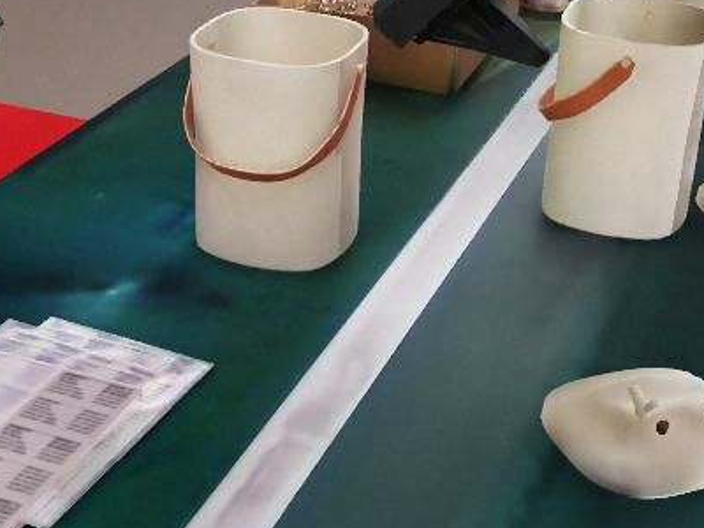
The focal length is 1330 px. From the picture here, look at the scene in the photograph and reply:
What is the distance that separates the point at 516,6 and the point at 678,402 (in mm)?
731

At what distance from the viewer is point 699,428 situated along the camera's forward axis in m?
0.672

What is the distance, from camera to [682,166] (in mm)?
909

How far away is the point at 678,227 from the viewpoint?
942 millimetres

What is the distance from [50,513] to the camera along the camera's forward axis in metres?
0.646

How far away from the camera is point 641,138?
892mm

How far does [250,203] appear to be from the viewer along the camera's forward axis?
2.788 ft

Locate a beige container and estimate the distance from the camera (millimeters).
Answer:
(657, 51), 861 millimeters

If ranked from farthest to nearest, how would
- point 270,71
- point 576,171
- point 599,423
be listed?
point 576,171 → point 270,71 → point 599,423

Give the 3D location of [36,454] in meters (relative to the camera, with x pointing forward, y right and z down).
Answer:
(0.680, -0.162, 0.098)

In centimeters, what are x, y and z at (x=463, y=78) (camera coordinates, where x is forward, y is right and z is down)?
(118.0, 9.9, -16.4)

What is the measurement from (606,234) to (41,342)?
39.6 centimetres

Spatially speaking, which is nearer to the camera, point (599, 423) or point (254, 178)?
point (599, 423)

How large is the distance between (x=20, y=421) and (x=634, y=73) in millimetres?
449

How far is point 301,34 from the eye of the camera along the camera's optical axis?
0.898 m

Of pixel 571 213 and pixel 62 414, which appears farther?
pixel 571 213

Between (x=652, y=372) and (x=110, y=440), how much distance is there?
30.2 cm

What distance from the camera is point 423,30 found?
2.434 feet
